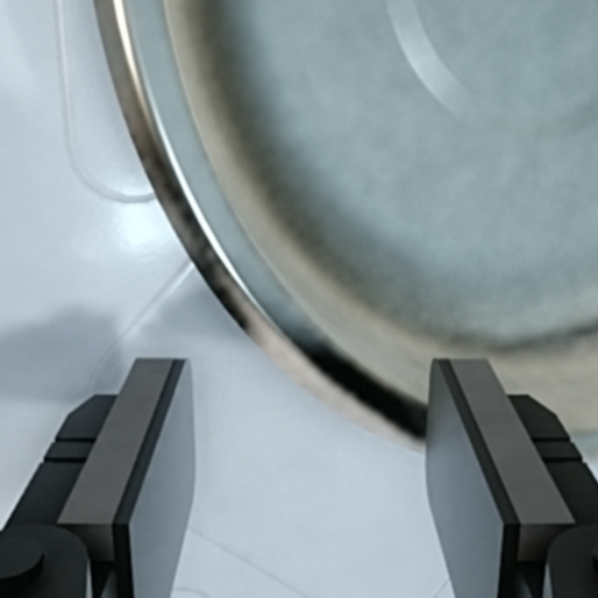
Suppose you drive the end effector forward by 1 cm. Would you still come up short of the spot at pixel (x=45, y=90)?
yes
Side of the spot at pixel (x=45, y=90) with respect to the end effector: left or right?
Left, judging by the image.
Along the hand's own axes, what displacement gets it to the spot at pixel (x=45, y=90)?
Move the gripper 3.7 cm left, 4.3 cm up and 2.2 cm forward.
